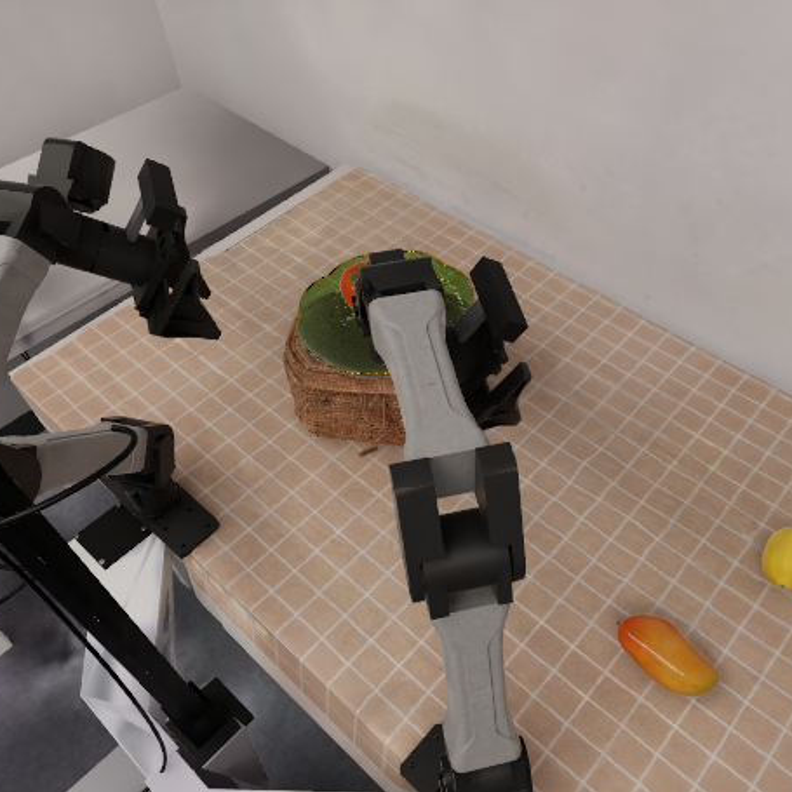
The physical width of the orange mango comes out to 2.4 inches.
In camera coordinates, the orange mango has a depth of 32.4 inches.
